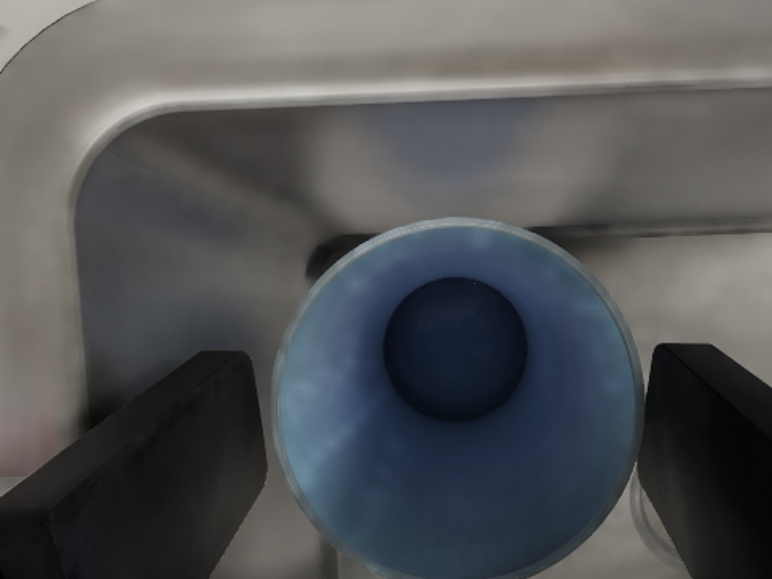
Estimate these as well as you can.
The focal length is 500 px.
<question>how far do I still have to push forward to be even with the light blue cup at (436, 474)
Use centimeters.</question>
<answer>1 centimeter.</answer>
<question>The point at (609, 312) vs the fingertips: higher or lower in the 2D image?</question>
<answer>In the 2D image, the point at (609, 312) appears higher than the fingertips.</answer>
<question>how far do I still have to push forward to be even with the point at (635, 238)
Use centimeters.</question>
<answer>6 centimeters.</answer>
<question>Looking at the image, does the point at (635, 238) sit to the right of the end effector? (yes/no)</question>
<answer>Yes.</answer>
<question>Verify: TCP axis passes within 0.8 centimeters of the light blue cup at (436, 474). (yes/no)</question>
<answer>No.</answer>
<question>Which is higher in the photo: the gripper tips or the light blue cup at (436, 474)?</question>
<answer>The gripper tips are higher in the photo.</answer>
